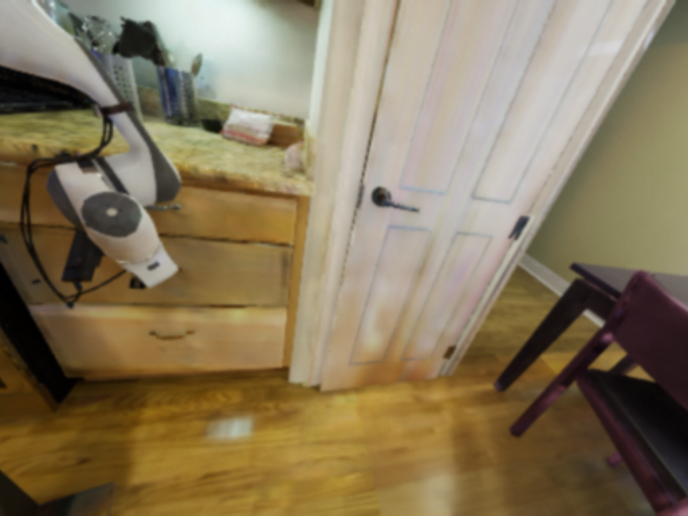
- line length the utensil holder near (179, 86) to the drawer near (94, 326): 84.5 centimetres
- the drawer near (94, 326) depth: 81.2 centimetres
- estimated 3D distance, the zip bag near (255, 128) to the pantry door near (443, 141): 66.5 centimetres
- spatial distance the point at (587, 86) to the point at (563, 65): 11.3 centimetres
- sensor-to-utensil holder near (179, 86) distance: 93.9 centimetres
